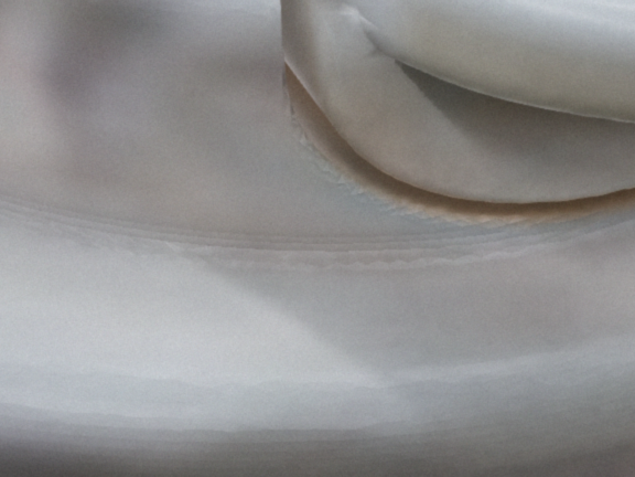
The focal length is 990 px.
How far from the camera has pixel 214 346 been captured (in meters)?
0.028

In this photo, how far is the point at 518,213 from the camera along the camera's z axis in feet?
0.103

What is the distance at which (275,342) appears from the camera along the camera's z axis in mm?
28

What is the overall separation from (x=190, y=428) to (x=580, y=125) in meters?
0.014

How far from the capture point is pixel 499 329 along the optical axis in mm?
29

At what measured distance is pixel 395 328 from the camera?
0.029 meters

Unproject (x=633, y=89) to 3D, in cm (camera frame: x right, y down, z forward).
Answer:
(0.7, -0.3, 2.3)

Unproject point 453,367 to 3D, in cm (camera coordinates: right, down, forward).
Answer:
(0.4, 0.4, 2.8)

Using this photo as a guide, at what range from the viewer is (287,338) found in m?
0.028

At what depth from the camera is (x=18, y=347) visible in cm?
2.8

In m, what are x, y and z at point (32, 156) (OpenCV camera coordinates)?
(-0.009, -0.002, 0.030)

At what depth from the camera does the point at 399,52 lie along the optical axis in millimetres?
26

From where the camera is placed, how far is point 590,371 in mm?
28
